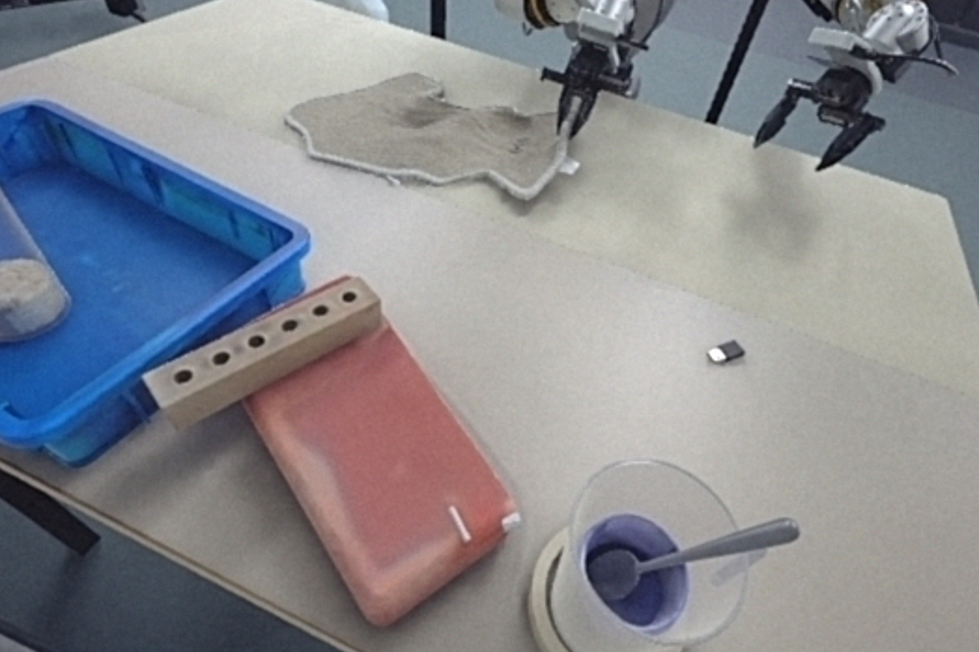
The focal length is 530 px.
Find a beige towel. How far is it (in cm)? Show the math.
Pixel: (408, 114)
Endpoints: (284, 113), (565, 147)
Size in pixels = √((565 - 284)² + (147 - 113)²) = 283 px
Actual size ≈ 36.4 cm
Distance = focal length × actual size / size in pixels = 530 × 36.4 / 283 = 68.2 cm
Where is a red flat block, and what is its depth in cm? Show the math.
Pixel: (340, 410)
Endpoints: (321, 355), (450, 578)
Size in pixels = √((450 - 321)² + (578 - 355)²) = 258 px
Actual size ≈ 18.1 cm
Distance = focal length × actual size / size in pixels = 530 × 18.1 / 258 = 37.2 cm
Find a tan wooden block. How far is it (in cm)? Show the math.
Pixel: (288, 342)
Endpoints: (254, 323), (280, 376)
Size in pixels = √((280 - 254)² + (376 - 323)²) = 59 px
Actual size ≈ 4.1 cm
Distance = focal length × actual size / size in pixels = 530 × 4.1 / 59 = 36.8 cm
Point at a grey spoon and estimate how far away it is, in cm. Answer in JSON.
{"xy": [615, 572], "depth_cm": 30.6}
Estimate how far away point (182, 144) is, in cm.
61.7
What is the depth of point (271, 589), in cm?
32.6
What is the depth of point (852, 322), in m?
0.563
